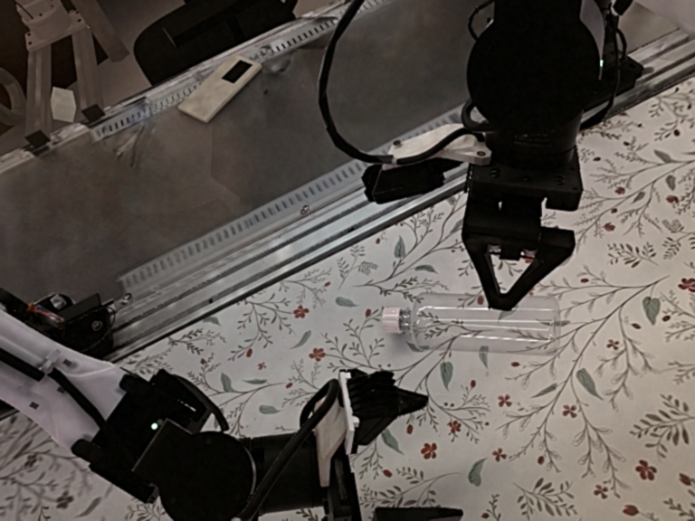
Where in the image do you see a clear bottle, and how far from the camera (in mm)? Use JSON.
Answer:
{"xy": [538, 338], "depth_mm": 524}

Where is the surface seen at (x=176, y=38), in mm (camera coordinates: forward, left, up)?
(1198, 388, 502)

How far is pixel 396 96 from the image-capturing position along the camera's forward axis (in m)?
0.832

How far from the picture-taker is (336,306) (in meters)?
0.658

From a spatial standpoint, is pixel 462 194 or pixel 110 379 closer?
pixel 110 379

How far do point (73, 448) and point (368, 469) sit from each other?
28.9 cm

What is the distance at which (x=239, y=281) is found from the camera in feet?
2.336

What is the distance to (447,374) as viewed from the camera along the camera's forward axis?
1.900 ft

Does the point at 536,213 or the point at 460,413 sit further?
the point at 460,413

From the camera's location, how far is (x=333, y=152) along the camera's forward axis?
2.609ft

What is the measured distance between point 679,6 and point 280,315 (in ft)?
2.331

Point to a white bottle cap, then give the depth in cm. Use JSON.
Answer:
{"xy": [392, 317], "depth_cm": 58.1}

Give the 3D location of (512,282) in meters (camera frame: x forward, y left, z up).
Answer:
(0.619, -0.193, -0.026)

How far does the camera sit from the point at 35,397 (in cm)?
35.7

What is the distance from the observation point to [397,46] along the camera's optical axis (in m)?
0.900

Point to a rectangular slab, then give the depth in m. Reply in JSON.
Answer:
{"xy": [218, 94], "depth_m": 0.921}

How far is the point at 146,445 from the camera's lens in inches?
15.57

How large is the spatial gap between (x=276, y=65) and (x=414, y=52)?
0.812 feet

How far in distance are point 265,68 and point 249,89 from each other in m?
0.059

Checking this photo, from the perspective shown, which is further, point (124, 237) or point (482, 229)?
point (124, 237)
